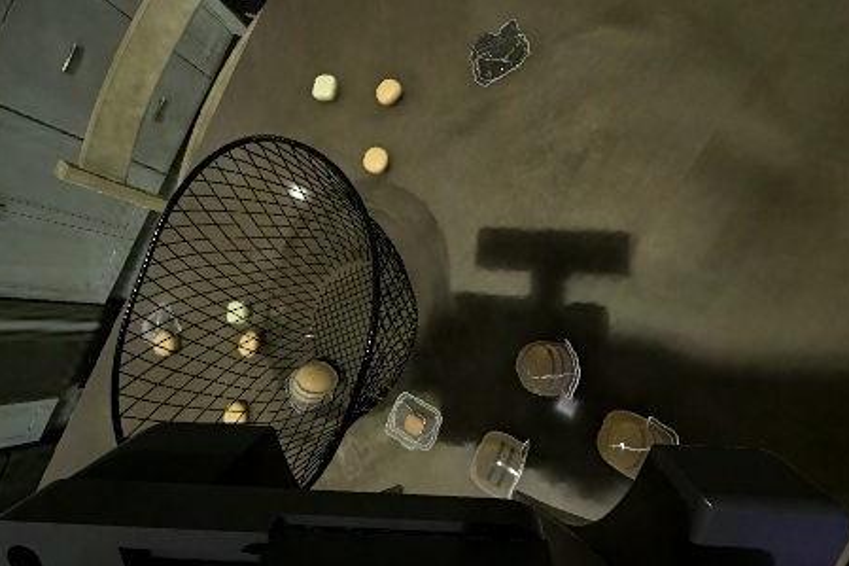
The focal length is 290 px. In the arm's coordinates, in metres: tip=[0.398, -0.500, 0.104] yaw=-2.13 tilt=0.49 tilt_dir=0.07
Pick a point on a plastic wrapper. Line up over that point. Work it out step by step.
Plastic wrapper: at (494, 59)
Spot straight below the gripper: (480, 458)
Offset right in the image ≈ -0.004 m
Offset up in the image ≈ 0.290 m
Image right, in the arm's axes = (cos(yaw), sin(yaw)) = (cos(-2.13), sin(-2.13)) = (-0.531, -0.848)
Image up, in the arm's axes = (-sin(yaw), cos(yaw)) = (0.848, -0.531)
Move = offset right × image right + offset up × image up = -0.004 × (-0.531, -0.848) + 0.290 × (0.848, -0.531) = (0.248, -0.151) m
New position = tip + move = (0.398, -0.500) + (0.248, -0.151) = (0.646, -0.651) m
Length of the move = √(0.248² + (-0.151)²) = 0.290 m
Lined up before the move (within 0.02 m)? 0.290 ≥ 0.02, so no
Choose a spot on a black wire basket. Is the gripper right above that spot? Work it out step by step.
Black wire basket: at (371, 233)
Spot straight below the gripper: (480, 458)
Offset right in the image ≈ -0.034 m
Offset up in the image ≈ 0.118 m
Image right, in the arm's axes = (cos(yaw), sin(yaw)) = (cos(-2.13), sin(-2.13)) = (-0.531, -0.848)
Image up, in the arm's axes = (-sin(yaw), cos(yaw)) = (0.848, -0.531)
Move = offset right × image right + offset up × image up = -0.034 × (-0.531, -0.848) + 0.118 × (0.848, -0.531) = (0.118, -0.034) m
New position = tip + move = (0.398, -0.500) + (0.118, -0.034) = (0.516, -0.534) m
Length of the move = √(0.118² + (-0.034)²) = 0.123 m
Lined up (within 0.02 m)? 0.123 ≥ 0.02, so no
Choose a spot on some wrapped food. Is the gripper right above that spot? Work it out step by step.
Wrapped food: at (303, 390)
Spot straight below the gripper: (480, 458)
Offset right in the image ≈ -0.138 m
Offset up in the image ≈ 0.028 m
Image right, in the arm's axes = (cos(yaw), sin(yaw)) = (cos(-2.13), sin(-2.13)) = (-0.531, -0.848)
Image up, in the arm's axes = (-sin(yaw), cos(yaw)) = (0.848, -0.531)
Move = offset right × image right + offset up × image up = -0.138 × (-0.531, -0.848) + 0.028 × (0.848, -0.531) = (0.097, 0.102) m
New position = tip + move = (0.398, -0.500) + (0.097, 0.102) = (0.495, -0.398) m
Length of the move = √(0.097² + 0.102²) = 0.141 m
Lined up (within 0.02 m)? 0.141 ≥ 0.02, so no
